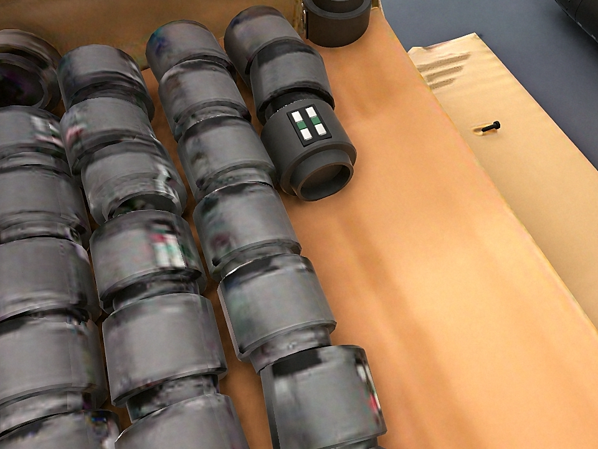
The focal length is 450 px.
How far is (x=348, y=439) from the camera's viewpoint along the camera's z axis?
9.3cm

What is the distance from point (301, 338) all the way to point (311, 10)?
126 mm

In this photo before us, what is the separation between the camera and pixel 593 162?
0.20 m

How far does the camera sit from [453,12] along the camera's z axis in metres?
0.26

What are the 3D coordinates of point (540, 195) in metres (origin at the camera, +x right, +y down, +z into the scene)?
(0.101, -0.012, 0.184)

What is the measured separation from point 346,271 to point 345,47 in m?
0.10

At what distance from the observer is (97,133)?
0.13 meters

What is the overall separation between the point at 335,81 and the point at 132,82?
0.07m

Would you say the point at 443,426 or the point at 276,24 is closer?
the point at 443,426

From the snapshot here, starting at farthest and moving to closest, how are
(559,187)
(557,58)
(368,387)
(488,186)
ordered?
1. (557,58)
2. (559,187)
3. (488,186)
4. (368,387)

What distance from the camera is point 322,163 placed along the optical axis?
13.3 cm

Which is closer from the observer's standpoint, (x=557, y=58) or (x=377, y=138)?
(x=377, y=138)

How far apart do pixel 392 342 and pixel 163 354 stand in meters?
0.06

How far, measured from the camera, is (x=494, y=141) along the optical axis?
0.649ft

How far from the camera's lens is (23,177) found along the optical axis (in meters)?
0.13

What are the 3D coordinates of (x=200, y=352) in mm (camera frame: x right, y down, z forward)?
(-23, 30, 106)

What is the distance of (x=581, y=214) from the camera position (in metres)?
0.18
